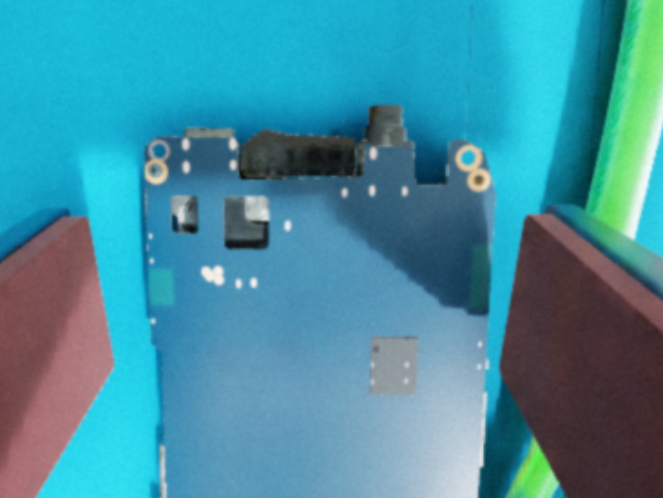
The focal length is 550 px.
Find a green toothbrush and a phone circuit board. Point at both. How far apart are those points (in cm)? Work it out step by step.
Green toothbrush: pixel (629, 116), depth ≈ 8.0 cm
Phone circuit board: pixel (290, 372), depth ≈ 9.1 cm
Gap in the image plane ≈ 6.2 cm
Depth gap = 9.1 - 8.0 = 1.1 cm
Total distance = √(gap in the image plane² + depth gap²) = √(6.2² + 1.1²) = 6.3 cm
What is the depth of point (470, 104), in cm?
9.1
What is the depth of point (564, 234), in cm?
6.1
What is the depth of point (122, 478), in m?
0.101
